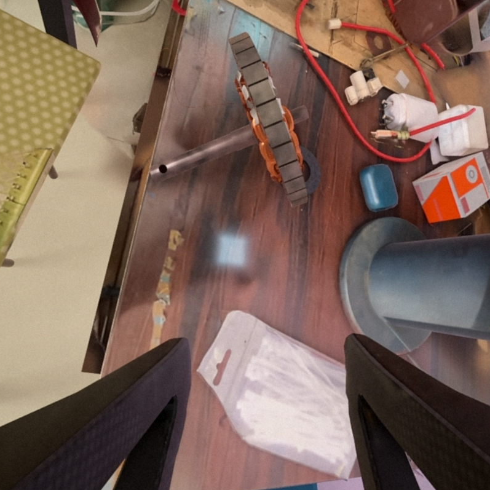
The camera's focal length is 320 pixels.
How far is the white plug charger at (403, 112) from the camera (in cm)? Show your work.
True size: about 6.8 cm
Opposite edges: (384, 113), (437, 111)
Apparent size = sqrt((437 - 384)^2 + (113 - 111)^2) = 53 px
Depth = focal length * true size / apparent size = 320 * 6.8 / 53 = 41.1 cm
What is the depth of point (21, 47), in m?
0.478
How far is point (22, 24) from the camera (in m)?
0.482
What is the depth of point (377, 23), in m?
0.401
